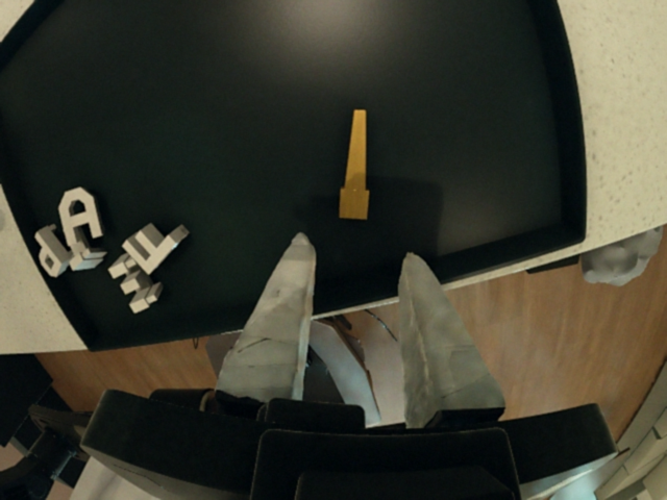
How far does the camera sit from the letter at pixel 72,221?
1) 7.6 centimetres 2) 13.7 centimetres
2
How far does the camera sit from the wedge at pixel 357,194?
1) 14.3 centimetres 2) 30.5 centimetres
1
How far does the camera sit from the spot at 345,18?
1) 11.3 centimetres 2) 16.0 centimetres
1
